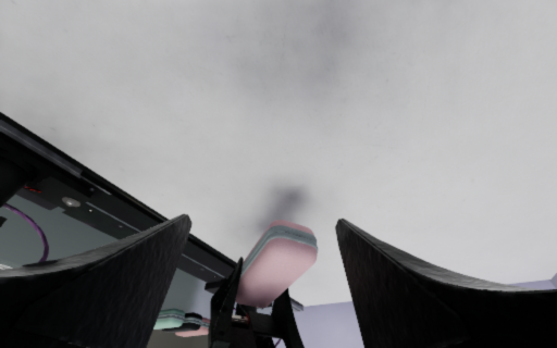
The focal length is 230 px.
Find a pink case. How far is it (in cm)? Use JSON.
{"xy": [259, 273], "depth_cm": 29.6}
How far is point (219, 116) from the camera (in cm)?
26.6
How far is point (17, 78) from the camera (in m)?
0.238
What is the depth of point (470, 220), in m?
0.409
